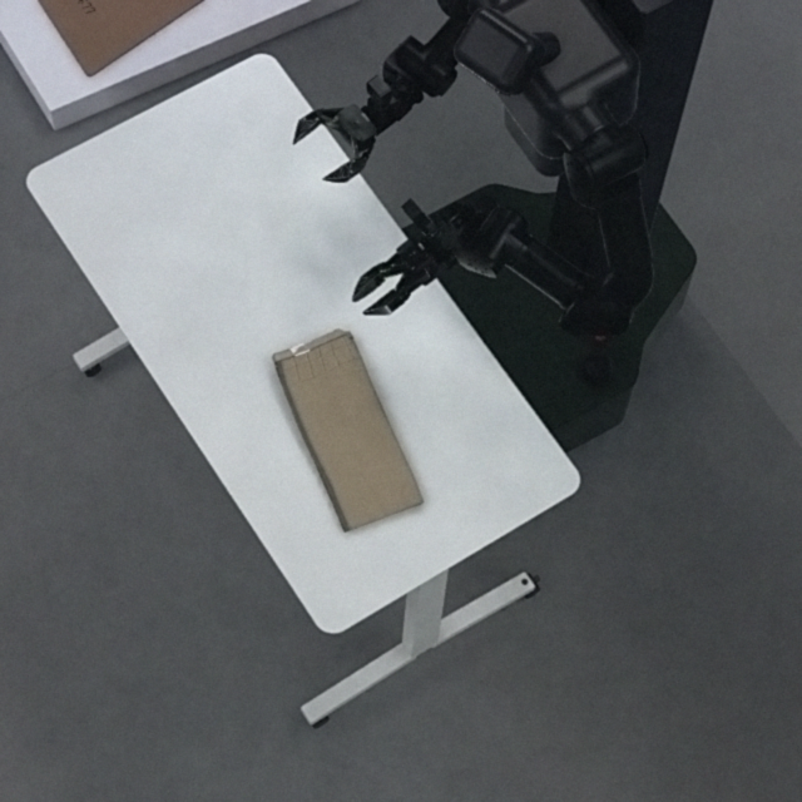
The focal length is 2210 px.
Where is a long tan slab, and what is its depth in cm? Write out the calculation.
Pixel: (361, 453)
Edges: (309, 342), (384, 517)
Apparent size = √((384 - 309)² + (517 - 342)²) = 190 px
Actual size ≈ 39.2 cm
Distance = focal length × actual size / apparent size = 2210 × 39.2 / 190 = 456.0 cm
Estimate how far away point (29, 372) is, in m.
5.264
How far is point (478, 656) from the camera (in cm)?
499.6
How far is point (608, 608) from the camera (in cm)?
505.0
